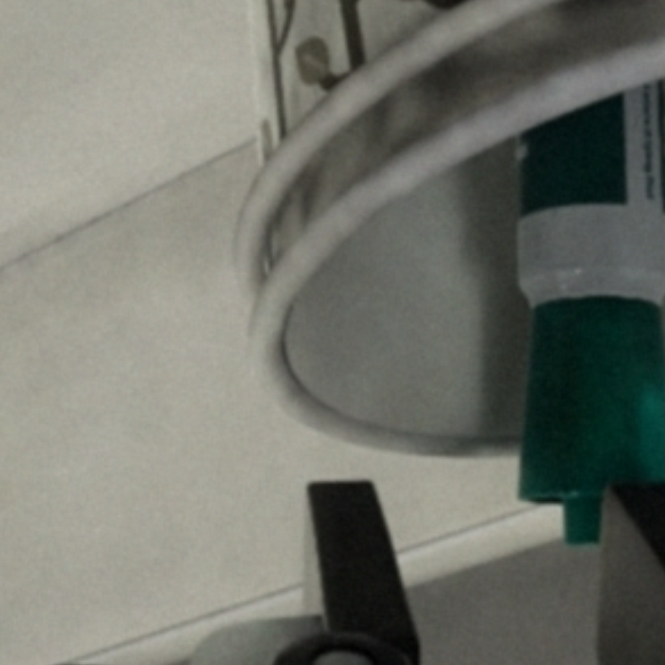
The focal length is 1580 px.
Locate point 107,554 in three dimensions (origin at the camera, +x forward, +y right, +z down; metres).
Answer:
(0.344, -0.049, 0.049)

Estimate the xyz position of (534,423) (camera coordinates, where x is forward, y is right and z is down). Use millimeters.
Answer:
(185, 23, 10)

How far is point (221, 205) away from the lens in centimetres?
35.4

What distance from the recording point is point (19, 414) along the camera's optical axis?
14.57 inches

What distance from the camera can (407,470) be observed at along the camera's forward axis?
310 millimetres

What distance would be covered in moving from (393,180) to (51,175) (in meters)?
0.234

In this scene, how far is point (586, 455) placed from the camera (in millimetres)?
179

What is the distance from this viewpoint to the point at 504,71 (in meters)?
0.128

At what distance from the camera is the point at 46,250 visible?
38.0 cm

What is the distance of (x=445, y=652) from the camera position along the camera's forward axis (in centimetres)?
31.8

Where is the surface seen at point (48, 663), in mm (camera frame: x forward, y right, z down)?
(345, -62, 73)

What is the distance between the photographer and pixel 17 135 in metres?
0.333

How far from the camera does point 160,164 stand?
14.00 inches
